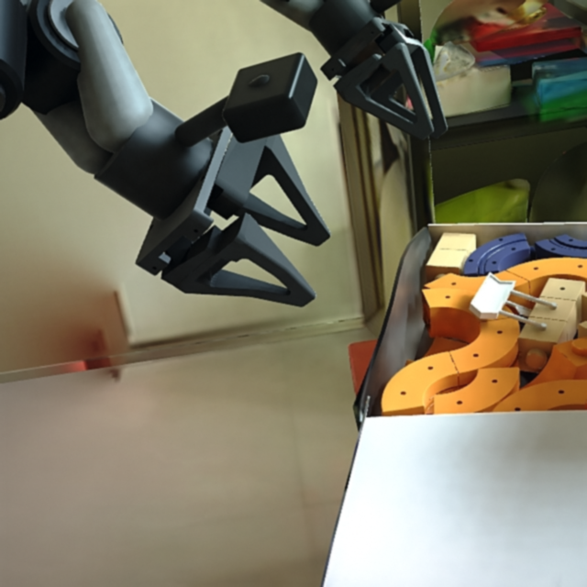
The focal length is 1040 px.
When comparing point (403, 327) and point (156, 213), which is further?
point (403, 327)

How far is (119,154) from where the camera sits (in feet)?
1.892

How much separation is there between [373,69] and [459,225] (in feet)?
0.786

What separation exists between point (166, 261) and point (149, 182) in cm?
4.7

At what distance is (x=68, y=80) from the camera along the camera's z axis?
579 millimetres

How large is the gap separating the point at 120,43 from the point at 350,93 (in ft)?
1.118

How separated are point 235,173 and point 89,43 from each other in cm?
10.7

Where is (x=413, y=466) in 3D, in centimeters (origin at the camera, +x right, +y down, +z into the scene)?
(8.8, 12.7, 76.3)

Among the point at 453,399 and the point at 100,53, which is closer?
the point at 100,53

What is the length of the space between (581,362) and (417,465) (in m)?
0.175

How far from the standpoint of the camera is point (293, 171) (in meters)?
0.642

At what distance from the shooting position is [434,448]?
2.525 ft

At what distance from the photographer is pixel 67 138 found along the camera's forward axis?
59.4cm

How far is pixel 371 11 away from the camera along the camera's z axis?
35.68 inches

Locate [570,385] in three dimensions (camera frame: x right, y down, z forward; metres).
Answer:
(0.216, 0.072, 0.811)

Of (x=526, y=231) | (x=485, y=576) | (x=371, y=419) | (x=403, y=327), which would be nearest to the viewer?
(x=485, y=576)

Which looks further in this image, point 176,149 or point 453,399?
point 453,399

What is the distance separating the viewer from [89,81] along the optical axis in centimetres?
57.1

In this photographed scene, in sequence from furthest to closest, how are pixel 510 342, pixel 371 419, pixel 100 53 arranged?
1. pixel 510 342
2. pixel 371 419
3. pixel 100 53

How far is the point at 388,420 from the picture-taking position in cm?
80.2

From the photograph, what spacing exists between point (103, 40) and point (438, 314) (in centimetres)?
46.5

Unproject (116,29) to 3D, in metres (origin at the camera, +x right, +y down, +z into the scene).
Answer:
(-0.102, -0.152, 0.601)

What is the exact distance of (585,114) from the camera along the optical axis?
6.303 feet
